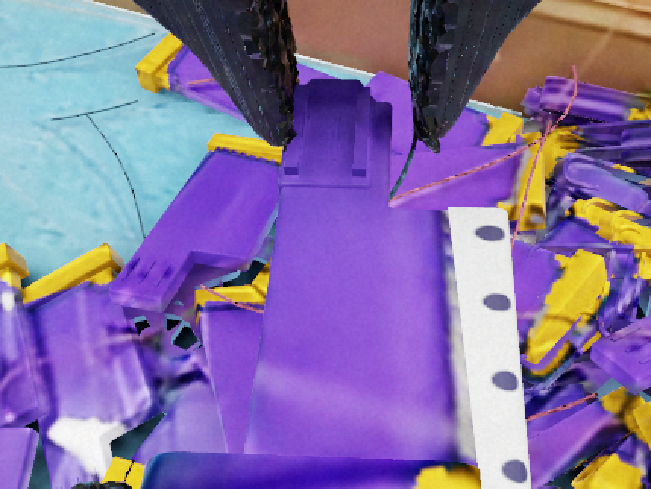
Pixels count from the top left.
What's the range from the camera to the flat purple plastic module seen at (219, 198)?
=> 26.4 centimeters
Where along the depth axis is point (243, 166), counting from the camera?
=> 27.9 centimeters
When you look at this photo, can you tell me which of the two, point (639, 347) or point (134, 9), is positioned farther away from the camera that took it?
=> point (134, 9)
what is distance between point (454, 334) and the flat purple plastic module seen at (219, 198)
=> 17.1 centimeters
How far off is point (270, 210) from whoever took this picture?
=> 25.9 centimeters
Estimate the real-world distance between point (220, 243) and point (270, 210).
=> 2.2 centimeters
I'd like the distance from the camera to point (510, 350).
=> 10.1 centimeters
